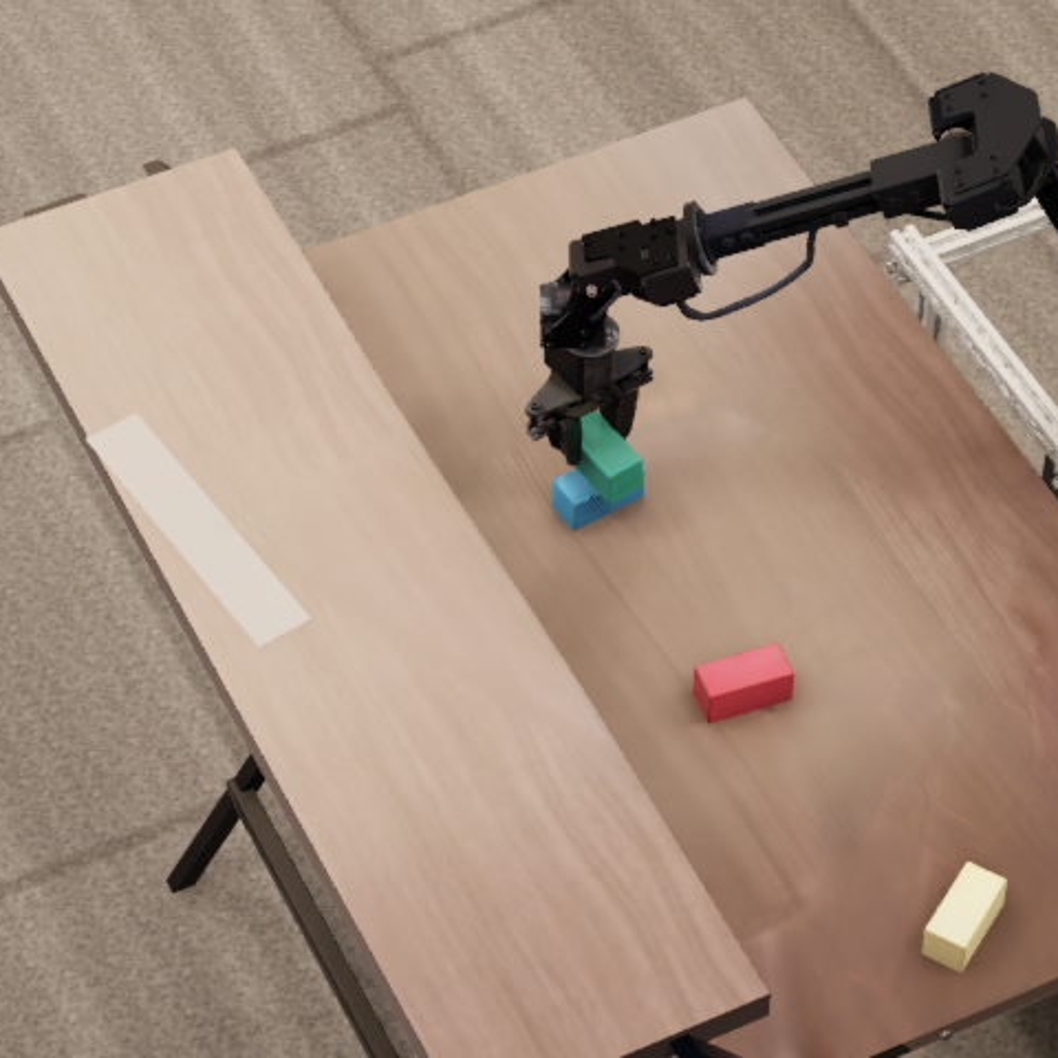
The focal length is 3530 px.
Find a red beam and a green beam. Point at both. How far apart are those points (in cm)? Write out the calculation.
Red beam: pixel (721, 695), depth ~ 233.8 cm
Green beam: pixel (600, 468), depth ~ 241.5 cm
Gap across the image ~ 17.0 cm
Depth gap = 241.5 - 233.8 = 7.7 cm
Total distance = sqrt(gap across the image**2 + depth gap**2) = sqrt(17.0**2 + 7.7**2) = 18.7 cm
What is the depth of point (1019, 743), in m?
2.344
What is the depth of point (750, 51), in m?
3.835
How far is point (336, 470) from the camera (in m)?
2.340
